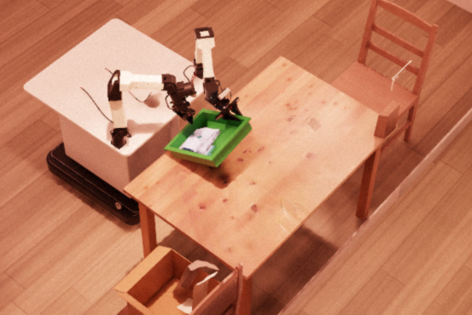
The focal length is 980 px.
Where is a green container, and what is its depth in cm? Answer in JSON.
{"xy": [237, 128], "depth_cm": 451.4}
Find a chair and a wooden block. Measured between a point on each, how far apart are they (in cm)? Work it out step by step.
Chair: pixel (360, 90), depth ≈ 545.8 cm
Wooden block: pixel (387, 116), depth ≈ 470.1 cm
Difference in the image plane ≈ 18.0 cm
Depth difference = 545.8 - 470.1 = 75.7 cm
Distance = √(difference in the image plane² + depth difference²) = √(18.0² + 75.7²) = 77.8 cm
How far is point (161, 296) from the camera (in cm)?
453.1
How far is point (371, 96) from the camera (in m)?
5.432
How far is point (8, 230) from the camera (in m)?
5.270
